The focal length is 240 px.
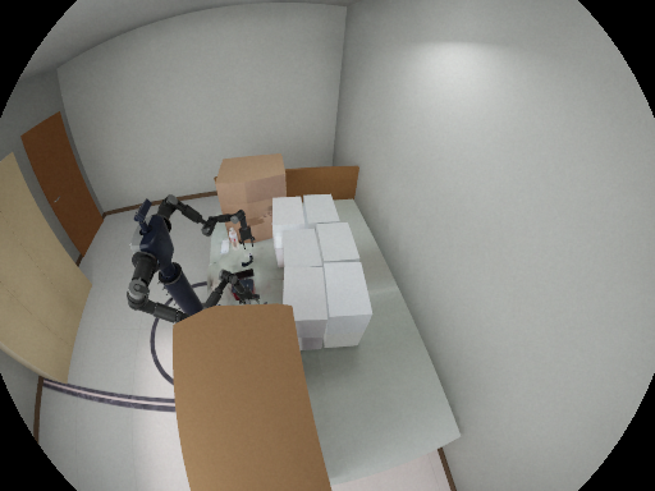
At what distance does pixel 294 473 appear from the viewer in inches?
20.52

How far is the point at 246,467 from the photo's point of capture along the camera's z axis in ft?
1.691

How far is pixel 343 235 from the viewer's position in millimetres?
1569

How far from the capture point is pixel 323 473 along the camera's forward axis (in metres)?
0.528

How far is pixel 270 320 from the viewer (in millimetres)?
929

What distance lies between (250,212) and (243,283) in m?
0.566

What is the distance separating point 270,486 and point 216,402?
0.352 meters

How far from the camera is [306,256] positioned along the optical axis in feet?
4.821

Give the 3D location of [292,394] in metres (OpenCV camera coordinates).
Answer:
(-0.122, 0.518, 0.726)

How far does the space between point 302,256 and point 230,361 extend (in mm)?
802

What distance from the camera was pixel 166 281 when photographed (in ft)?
4.426

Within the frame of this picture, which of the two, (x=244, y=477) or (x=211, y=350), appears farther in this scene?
(x=211, y=350)

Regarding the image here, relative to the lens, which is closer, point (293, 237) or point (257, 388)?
point (257, 388)

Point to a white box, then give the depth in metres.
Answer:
[287,210], 1.718 metres

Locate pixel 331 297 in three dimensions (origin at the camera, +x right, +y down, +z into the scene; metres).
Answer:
(0.023, 0.268, 1.234)

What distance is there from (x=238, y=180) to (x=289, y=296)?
0.969 m

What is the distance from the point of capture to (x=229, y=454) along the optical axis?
0.538m

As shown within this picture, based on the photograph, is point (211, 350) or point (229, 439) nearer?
point (229, 439)
